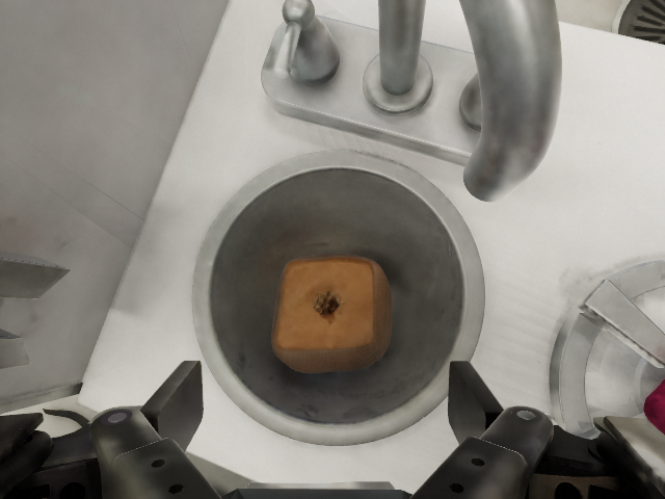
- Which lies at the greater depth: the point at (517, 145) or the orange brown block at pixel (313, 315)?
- The orange brown block at pixel (313, 315)
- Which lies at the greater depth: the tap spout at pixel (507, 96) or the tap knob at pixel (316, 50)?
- The tap knob
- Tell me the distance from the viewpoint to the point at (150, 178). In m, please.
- Approximately 0.269 m
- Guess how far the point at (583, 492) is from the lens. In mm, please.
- Approximately 100 mm
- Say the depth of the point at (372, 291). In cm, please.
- Approximately 26.5 cm
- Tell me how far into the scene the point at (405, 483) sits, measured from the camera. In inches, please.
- Approximately 9.4 in
